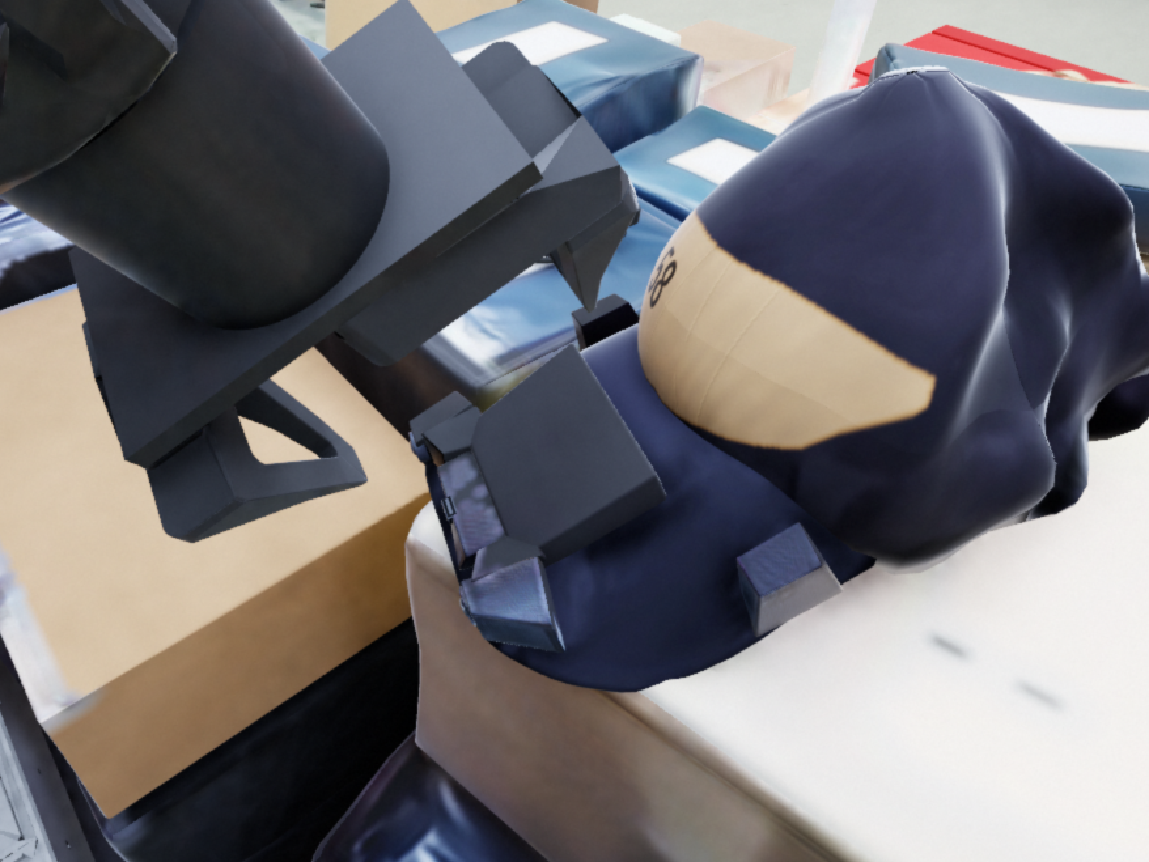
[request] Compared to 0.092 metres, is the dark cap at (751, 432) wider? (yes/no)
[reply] yes
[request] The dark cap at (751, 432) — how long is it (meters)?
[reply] 0.276
